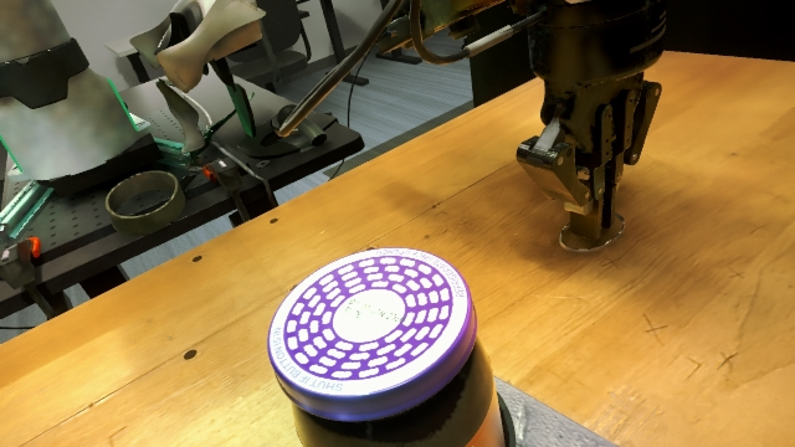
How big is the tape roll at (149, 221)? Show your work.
Actual size ≈ 9.4 cm
Opposite edges: (109, 216), (186, 187)
Apparent size = sqrt((186 - 109)^2 + (216 - 187)^2) = 82 px
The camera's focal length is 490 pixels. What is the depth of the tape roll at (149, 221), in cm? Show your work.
Depth = focal length * actual size / apparent size = 490 * 9.4 / 82 = 56.2 cm
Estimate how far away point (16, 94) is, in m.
0.580
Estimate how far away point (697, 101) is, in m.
0.524
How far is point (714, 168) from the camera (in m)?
0.416
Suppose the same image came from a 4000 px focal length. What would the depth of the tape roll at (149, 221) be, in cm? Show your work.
Depth = focal length * actual size / apparent size = 4000 * 9.4 / 82 = 458.5 cm
